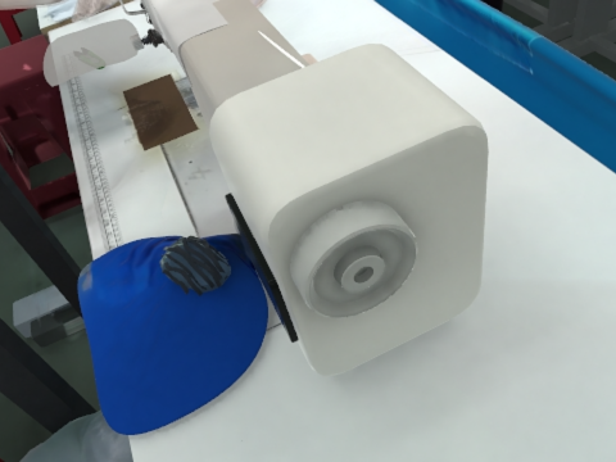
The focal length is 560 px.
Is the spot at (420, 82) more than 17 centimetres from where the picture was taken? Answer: Yep
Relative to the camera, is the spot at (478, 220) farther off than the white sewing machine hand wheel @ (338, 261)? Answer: Yep
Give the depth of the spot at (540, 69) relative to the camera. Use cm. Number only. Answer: 80.9
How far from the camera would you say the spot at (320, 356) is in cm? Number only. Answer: 44.1
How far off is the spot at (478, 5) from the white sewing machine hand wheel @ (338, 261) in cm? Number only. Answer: 70.0
